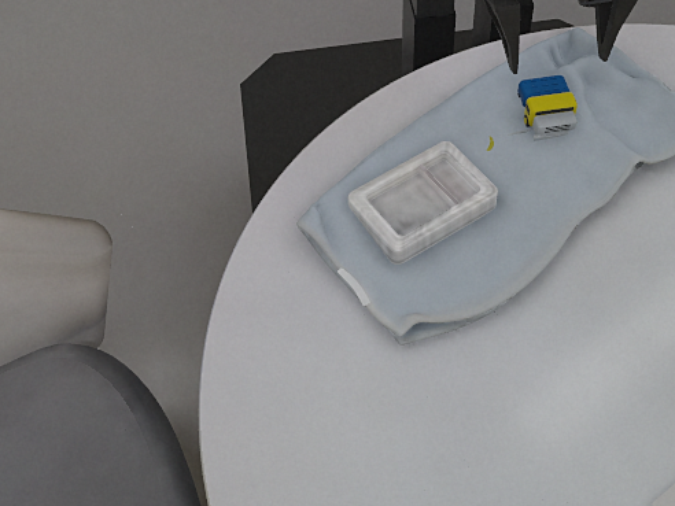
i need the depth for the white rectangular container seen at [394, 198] 87.9 cm.
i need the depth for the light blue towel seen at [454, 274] 84.1 cm.
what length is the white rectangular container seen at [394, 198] 11.6 cm.
